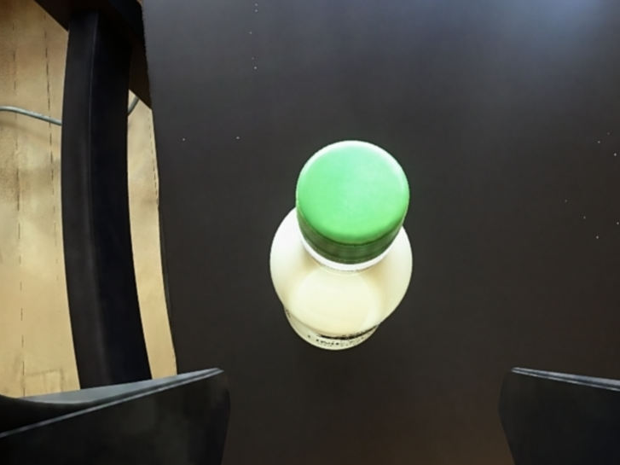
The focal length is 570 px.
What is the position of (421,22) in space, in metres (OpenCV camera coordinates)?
(0.064, -0.120, 0.325)

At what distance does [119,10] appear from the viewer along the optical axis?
14.62 inches

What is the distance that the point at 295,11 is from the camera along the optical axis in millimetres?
328

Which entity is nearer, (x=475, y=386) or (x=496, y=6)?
(x=475, y=386)

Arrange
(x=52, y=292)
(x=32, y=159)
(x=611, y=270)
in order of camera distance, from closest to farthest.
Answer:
1. (x=611, y=270)
2. (x=52, y=292)
3. (x=32, y=159)

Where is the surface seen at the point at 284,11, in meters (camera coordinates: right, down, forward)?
(-0.015, -0.127, 0.328)

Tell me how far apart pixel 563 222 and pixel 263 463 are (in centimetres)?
19.0

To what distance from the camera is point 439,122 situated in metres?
0.31

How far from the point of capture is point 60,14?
0.36 meters

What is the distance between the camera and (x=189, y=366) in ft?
0.91

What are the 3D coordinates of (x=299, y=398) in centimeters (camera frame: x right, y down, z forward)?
(-0.5, 7.8, 27.3)

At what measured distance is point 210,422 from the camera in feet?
0.33

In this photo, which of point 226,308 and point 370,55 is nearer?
point 226,308

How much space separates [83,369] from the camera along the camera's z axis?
0.30 m

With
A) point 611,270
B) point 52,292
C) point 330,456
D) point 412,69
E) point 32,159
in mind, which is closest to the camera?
point 330,456

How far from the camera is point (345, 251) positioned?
0.413 ft

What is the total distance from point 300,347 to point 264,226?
64mm

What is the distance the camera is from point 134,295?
35.1 centimetres

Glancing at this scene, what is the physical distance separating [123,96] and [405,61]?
19.0cm

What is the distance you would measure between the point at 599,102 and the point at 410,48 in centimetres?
10.8

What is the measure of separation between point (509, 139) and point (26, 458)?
0.980ft

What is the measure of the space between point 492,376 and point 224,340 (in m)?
0.13

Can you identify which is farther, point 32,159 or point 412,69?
point 32,159
